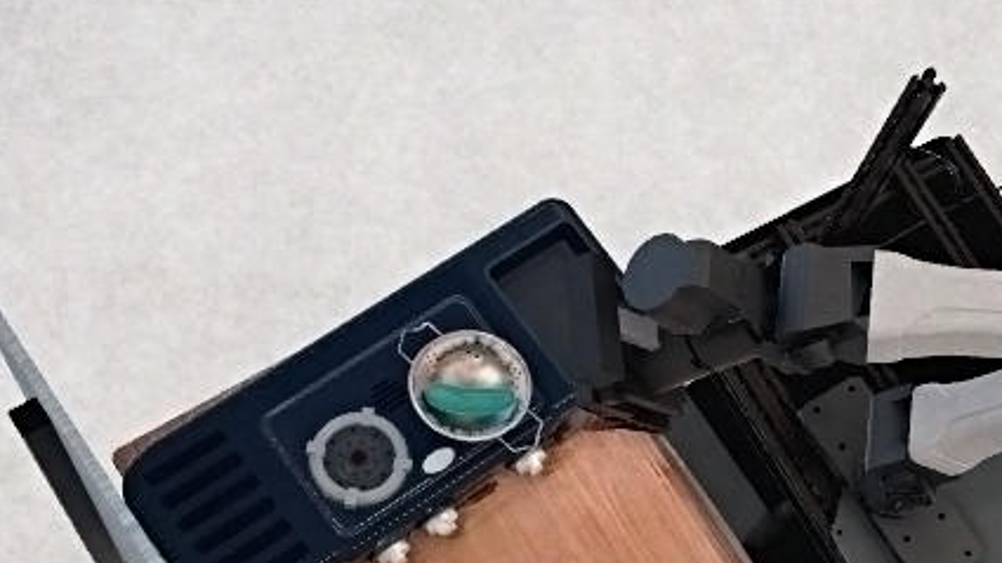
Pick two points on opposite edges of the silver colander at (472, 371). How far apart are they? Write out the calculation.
Actual size ≈ 9.2 cm
Endpoints: (459, 440), (481, 332)
Size in the image = √((481 − 459)² + (440 − 332)²) = 110 px
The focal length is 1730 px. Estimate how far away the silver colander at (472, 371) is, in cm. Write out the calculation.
Depth = focal length × actual size / size in the image = 1730 × 9.2 / 110 = 144.7 cm
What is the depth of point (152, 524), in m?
1.375
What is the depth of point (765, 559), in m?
2.087
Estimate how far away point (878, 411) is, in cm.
142.3
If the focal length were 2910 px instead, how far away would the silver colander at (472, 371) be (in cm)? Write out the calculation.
Depth = focal length × actual size / size in the image = 2910 × 9.2 / 110 = 243.4 cm
